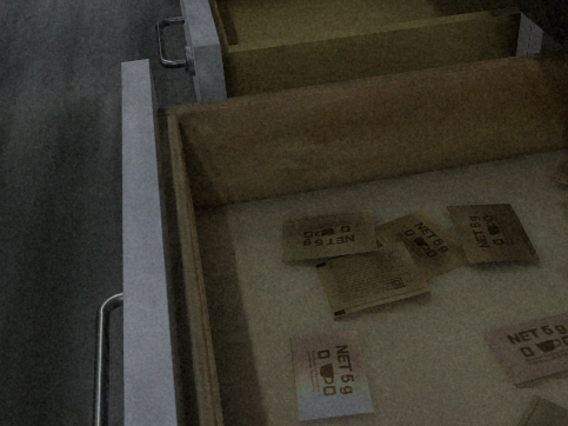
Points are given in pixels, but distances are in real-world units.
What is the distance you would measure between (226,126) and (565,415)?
27.2 centimetres

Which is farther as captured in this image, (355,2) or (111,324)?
(111,324)

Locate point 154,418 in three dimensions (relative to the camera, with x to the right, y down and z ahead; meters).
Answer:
(-0.046, 0.073, 0.263)

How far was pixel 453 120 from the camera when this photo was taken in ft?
1.718

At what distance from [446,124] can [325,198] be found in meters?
0.103

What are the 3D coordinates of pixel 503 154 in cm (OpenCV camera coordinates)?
(16.7, -4.4, 55.1)

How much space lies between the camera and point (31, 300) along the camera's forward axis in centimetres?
153.0

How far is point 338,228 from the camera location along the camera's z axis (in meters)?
0.491

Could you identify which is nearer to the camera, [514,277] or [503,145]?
[514,277]

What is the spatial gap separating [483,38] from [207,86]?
226 mm

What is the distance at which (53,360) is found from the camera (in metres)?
1.394

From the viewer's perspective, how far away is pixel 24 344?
4.704 ft

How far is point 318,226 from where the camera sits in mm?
496

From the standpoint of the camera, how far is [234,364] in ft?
1.356

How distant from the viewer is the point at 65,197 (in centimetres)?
181.9

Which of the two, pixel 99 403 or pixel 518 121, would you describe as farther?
pixel 518 121

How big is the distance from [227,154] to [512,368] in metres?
0.234
